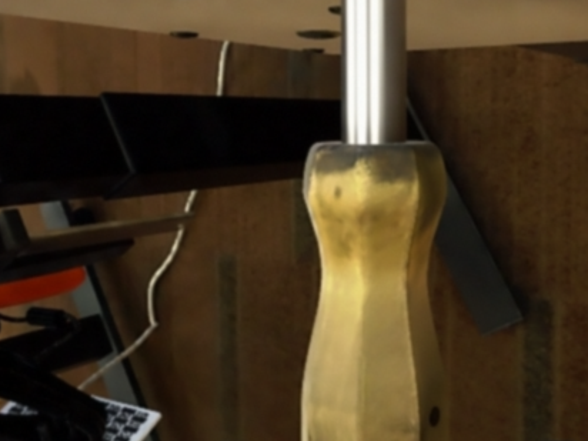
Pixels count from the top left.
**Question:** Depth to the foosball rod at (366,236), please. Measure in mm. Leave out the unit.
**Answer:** 164

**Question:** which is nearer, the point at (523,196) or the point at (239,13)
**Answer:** point at (239,13)

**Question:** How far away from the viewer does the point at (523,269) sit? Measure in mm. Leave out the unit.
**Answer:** 992

